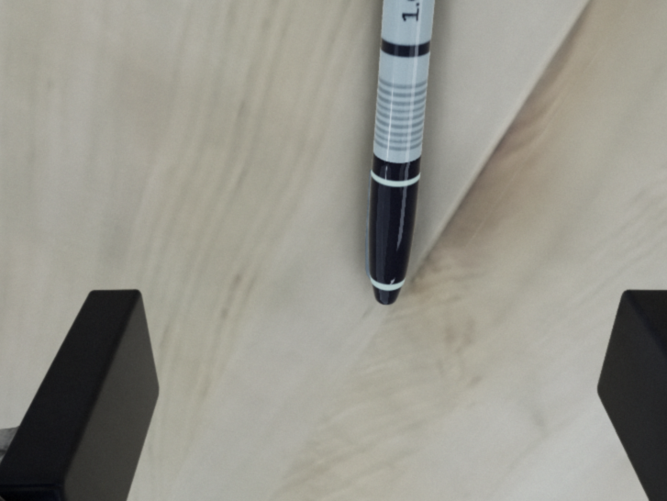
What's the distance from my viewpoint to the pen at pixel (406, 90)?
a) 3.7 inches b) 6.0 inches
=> b
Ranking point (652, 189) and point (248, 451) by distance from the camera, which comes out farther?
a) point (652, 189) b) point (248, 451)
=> b
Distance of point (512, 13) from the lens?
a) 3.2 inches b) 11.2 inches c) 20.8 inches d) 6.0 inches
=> d
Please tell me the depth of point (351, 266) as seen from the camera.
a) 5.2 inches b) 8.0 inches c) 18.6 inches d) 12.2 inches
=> b
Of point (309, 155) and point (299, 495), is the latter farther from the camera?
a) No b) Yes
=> b
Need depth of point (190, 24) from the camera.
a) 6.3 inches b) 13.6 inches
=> a
